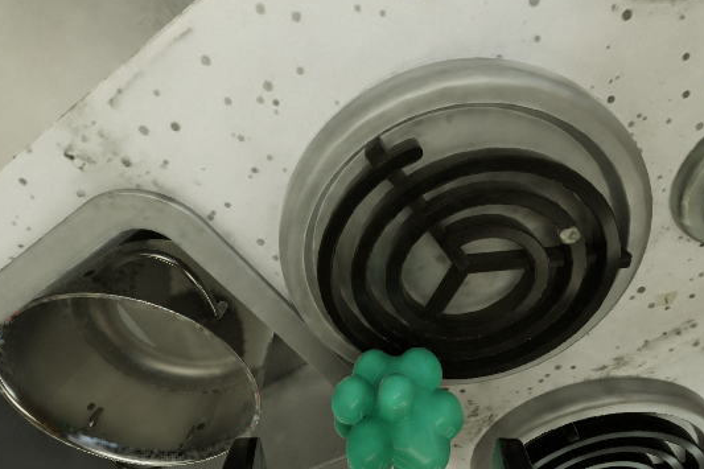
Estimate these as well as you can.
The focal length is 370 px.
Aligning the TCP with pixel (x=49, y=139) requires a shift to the left.
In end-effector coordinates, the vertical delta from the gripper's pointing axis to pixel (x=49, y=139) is 8 cm up.
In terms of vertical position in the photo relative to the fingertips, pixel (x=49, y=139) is further up.
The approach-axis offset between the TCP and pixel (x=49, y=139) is 5 cm.
